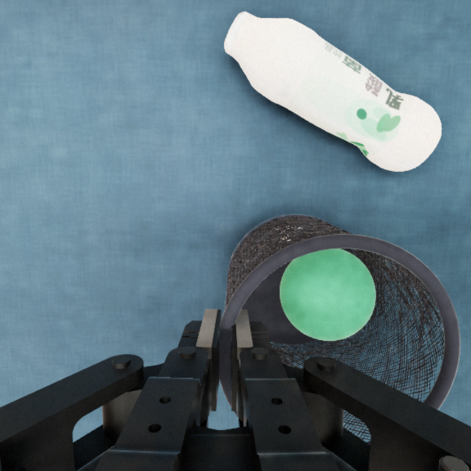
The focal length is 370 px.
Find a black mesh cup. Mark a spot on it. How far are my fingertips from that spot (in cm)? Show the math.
Where the fingertips would meet: pixel (225, 339), depth ≈ 14.9 cm
Black mesh cup: pixel (257, 263), depth ≈ 14.8 cm
Ahead = object depth − fingertip depth = 14.8 − 14.9 = -0.1 cm
Right of the fingertips ≈ 1.3 cm
Down from the fingertips ≈ -3.0 cm
Total distance = √(ahead² + right² + down²) = √((-0.1)² + 1.3² + (-3.0)²) = 3.3 cm
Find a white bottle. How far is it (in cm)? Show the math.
Pixel: (352, 92)
Edge pixels: (238, 32), (432, 151)
Size in the image = √((432 − 238)² + (151 − 32)²) = 228 px
Physical size ≈ 11.3 cm
Distance = focal length × physical size / size in the image = 370 × 11.3 / 228 = 18.3 cm
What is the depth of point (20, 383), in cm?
25.1
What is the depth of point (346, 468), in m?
0.070
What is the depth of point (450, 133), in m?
0.220
